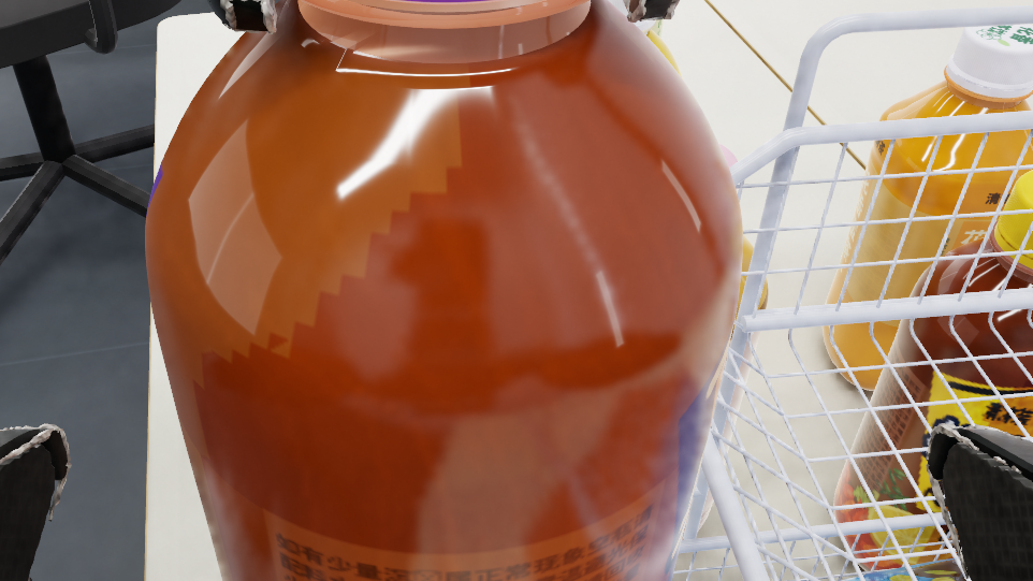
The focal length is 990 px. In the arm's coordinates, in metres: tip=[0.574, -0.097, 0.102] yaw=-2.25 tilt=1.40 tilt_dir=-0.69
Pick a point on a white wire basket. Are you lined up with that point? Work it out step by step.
White wire basket: pixel (968, 304)
Spot straight below the gripper: below the picture
Gap right in the picture ≈ 0.122 m
Gap up in the picture ≈ 0.121 m
Picture right, in the arm's axes = (cos(yaw), sin(yaw)) = (cos(-2.25), sin(-2.25)) = (-0.628, -0.778)
Picture up, in the arm's axes = (-sin(yaw), cos(yaw)) = (0.778, -0.628)
Move = gap right × picture right + gap up × picture up = 0.122 × (-0.628, -0.778) + 0.121 × (0.778, -0.628) = (0.018, -0.171) m
Target = tip + move = (0.574, -0.097) + (0.018, -0.171) = (0.592, -0.268) m
Distance to move = √(0.018² + (-0.171)²) = 0.172 m
Lined up (within 0.02 m)? 0.172 ≥ 0.02, so no
